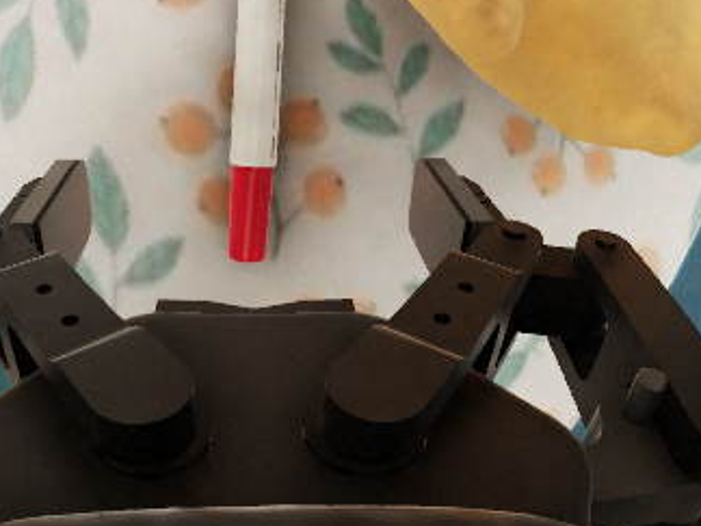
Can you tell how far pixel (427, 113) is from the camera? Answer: 0.235 m
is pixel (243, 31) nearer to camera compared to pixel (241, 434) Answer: No
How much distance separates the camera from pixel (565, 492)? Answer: 0.063 m
